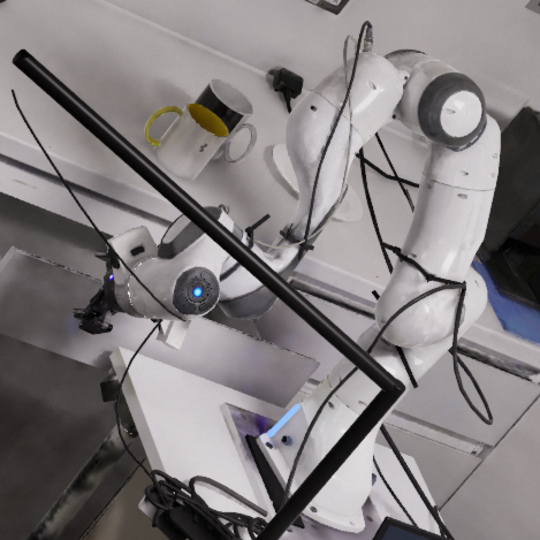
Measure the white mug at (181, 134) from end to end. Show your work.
True size ≈ 11.6 cm
Endpoints: (153, 112), (210, 157)
Size in the image = √((210 - 153)² + (157 - 112)²) = 73 px
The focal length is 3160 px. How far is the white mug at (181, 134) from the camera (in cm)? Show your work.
Distance = focal length · true size / size in the image = 3160 · 11.6 / 73 = 502.1 cm
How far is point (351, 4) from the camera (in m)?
5.56
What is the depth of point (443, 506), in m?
5.62
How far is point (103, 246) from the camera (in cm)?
515.9
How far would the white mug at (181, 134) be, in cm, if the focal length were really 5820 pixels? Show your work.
Distance = focal length · true size / size in the image = 5820 · 11.6 / 73 = 924.8 cm
